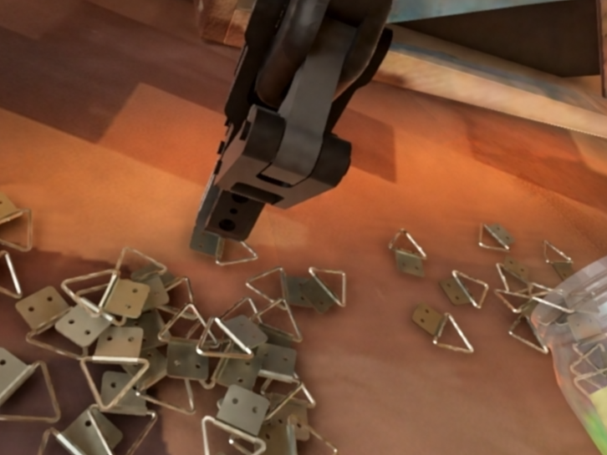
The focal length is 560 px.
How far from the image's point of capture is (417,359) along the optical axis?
0.253m

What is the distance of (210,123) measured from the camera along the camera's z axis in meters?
0.304

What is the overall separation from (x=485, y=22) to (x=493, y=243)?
0.691ft

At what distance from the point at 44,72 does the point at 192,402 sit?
0.621 feet

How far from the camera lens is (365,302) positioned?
262mm

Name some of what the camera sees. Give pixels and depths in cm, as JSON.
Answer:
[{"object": "triangular metal fastener", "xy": [208, 246], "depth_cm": 24.2}]

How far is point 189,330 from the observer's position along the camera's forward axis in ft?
0.708

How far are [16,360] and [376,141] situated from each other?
0.247 m

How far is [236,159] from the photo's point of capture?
136 millimetres

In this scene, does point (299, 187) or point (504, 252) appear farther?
point (504, 252)

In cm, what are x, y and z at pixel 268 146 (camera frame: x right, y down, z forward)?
(-0.8, -1.9, 12.6)

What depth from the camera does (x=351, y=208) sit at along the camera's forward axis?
11.96 inches

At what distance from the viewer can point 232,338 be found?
0.676ft

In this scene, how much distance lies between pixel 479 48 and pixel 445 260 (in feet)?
0.796

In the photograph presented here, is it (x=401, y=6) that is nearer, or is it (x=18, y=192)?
(x=18, y=192)

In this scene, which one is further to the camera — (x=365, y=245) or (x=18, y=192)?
(x=365, y=245)

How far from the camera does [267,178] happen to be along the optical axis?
14.9 cm

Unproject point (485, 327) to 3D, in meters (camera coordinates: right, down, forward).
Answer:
(0.086, 0.047, 0.283)
